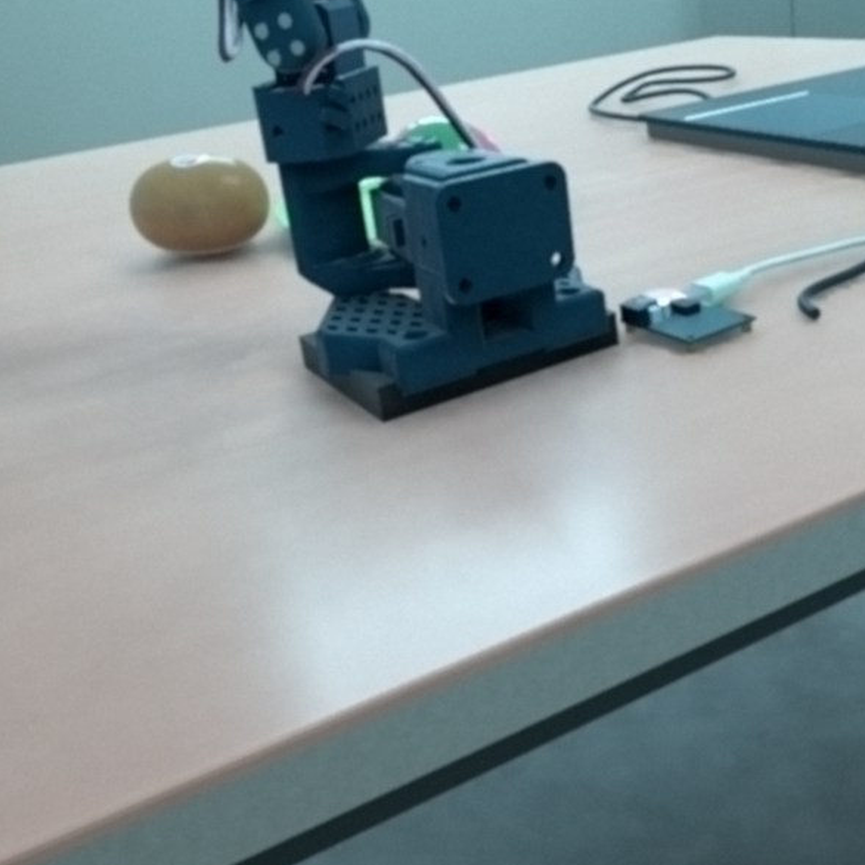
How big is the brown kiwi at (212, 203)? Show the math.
Real span ≈ 7.7 cm
Endpoints: (128, 203), (269, 203)
Apparent span = 269 − 128 = 141 px
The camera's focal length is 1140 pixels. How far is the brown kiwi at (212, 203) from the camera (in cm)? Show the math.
Distance from the camera = focal length × real span / apparent span = 1140 × 7.7 / 141 = 62.3 cm
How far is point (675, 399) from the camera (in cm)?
38.4
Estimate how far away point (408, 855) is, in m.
1.216
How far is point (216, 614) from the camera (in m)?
0.289
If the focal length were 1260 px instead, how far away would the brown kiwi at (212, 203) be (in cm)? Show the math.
Distance from the camera = focal length × real span / apparent span = 1260 × 7.7 / 141 = 68.8 cm
